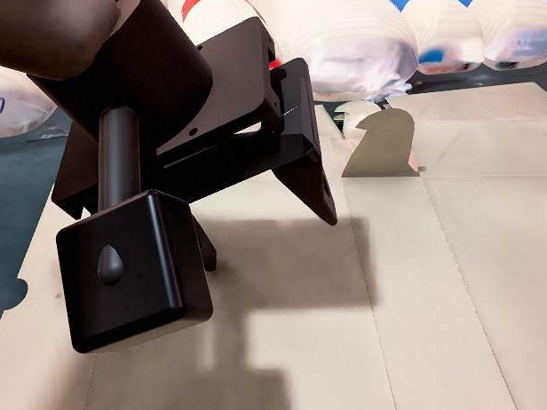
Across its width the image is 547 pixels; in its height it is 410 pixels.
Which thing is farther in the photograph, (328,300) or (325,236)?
(325,236)

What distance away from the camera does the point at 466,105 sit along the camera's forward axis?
482 mm

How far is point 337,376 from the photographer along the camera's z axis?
27.7cm

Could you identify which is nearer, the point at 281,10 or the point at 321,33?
the point at 321,33

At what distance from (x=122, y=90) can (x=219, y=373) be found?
13.6 cm

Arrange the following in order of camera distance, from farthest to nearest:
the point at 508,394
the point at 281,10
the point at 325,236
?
1. the point at 281,10
2. the point at 325,236
3. the point at 508,394

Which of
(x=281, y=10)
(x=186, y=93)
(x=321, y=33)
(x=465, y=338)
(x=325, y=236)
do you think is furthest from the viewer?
(x=281, y=10)

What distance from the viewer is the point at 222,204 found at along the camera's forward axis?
37.5 centimetres

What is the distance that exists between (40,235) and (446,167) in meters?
0.260

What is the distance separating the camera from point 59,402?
0.869 ft

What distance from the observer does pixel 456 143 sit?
1.377 ft

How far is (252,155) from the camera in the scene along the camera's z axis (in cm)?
23.6

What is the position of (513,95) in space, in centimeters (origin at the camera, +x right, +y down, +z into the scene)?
(19.7, -9.0, 49.7)

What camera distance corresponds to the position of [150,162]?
23.5cm

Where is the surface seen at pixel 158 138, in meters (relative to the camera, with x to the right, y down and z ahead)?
(-0.044, -0.025, 0.232)

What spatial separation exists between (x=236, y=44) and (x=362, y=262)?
14.4 cm

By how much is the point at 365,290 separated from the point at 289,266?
0.043 meters

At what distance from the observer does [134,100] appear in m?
0.220

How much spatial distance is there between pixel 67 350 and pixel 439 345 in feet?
0.582

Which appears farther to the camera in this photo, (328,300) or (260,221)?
(260,221)

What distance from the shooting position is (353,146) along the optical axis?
1.414ft

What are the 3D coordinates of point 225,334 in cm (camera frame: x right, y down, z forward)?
(-2.3, 6.3, 29.5)

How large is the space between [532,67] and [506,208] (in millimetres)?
253
